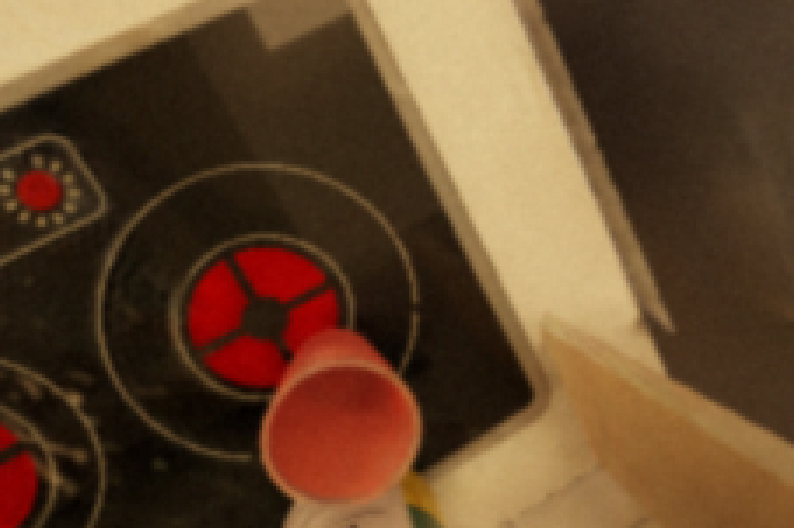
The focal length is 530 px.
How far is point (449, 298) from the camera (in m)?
0.203
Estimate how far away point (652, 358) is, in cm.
23.1
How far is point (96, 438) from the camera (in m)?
0.183
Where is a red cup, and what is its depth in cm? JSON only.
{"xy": [309, 438], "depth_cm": 17.2}
